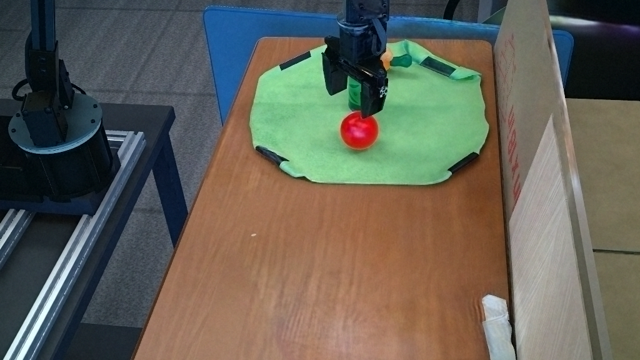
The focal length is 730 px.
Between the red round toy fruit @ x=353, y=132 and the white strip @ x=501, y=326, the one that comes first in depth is the white strip.
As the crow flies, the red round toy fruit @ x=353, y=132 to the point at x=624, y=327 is 35.5 cm.
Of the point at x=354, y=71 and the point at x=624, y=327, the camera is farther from the point at x=354, y=71.
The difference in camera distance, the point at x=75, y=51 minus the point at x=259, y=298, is 170.5 cm.
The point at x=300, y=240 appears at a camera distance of 76.3 cm.
